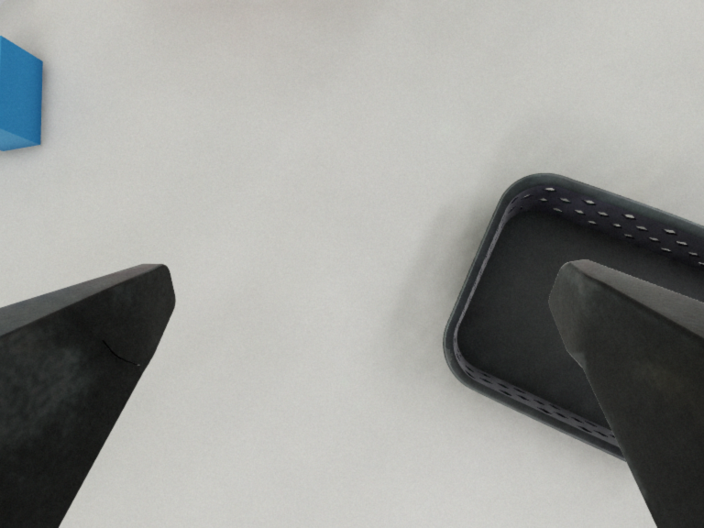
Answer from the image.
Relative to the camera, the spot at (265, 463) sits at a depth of 0.348 m.
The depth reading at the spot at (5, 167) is 0.433 m.
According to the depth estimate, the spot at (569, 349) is 0.087 m from the camera.
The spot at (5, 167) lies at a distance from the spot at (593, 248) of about 0.504 m.
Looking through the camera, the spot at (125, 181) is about 0.404 m away.
